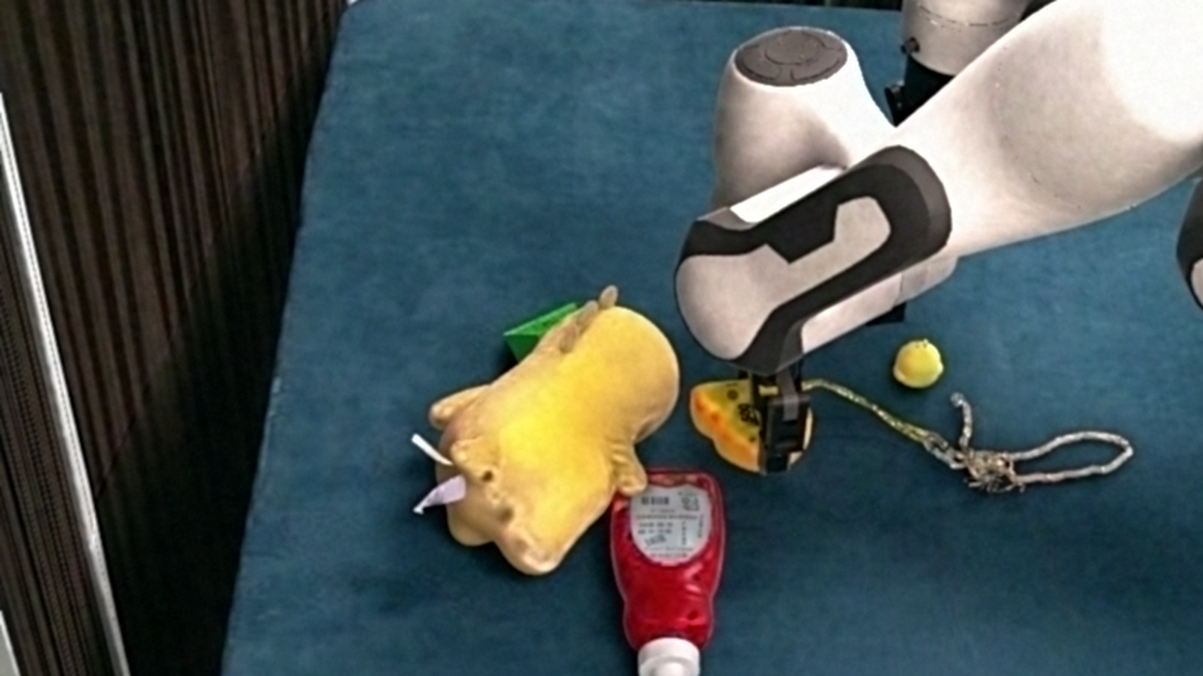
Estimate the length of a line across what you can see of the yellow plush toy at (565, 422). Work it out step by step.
Physical span ≈ 19.8 cm
Edge pixels: (448, 525), (664, 337)
Span in pixels = √((664 - 448)² + (525 - 337)²) = 286 px
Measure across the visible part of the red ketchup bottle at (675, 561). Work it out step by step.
Physical span ≈ 7.3 cm
Edge pixels: (613, 561), (721, 561)
Span in pixels = 721 - 613 = 108 px
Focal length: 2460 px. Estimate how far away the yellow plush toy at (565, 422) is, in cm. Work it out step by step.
Depth = focal length × physical span / span in pixels = 2460 × 19.8 / 286 = 170.3 cm
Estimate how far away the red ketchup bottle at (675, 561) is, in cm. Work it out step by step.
Depth = focal length × physical span / span in pixels = 2460 × 7.3 / 108 = 166.3 cm
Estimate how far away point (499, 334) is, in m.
1.835
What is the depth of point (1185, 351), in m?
1.862
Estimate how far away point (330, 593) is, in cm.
166.3
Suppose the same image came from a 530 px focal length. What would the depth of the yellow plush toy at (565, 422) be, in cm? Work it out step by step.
Depth = focal length × physical span / span in pixels = 530 × 19.8 / 286 = 36.7 cm
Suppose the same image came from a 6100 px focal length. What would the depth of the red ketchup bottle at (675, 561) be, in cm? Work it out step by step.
Depth = focal length × physical span / span in pixels = 6100 × 7.3 / 108 = 412.3 cm
